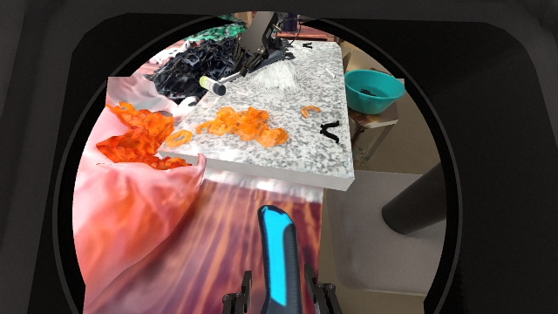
What left-right shift would put the TCP in line with the speckled slab at pixel x=334, y=159 (meters)? right: 0.088
Looking at the fingertips, which is closer: the spot at pixel x=174, y=81 or the spot at pixel x=127, y=206? spot at pixel x=127, y=206
the move, not forward, that aims the claw at the spot at pixel x=128, y=194 (meters)? left: 0.160; up: 0.084
The speckled slab at pixel x=334, y=159 — depth (meters)? Number only. 0.245
please estimate depth for the spot at pixel x=128, y=194
In meters, please. Number only. 0.174
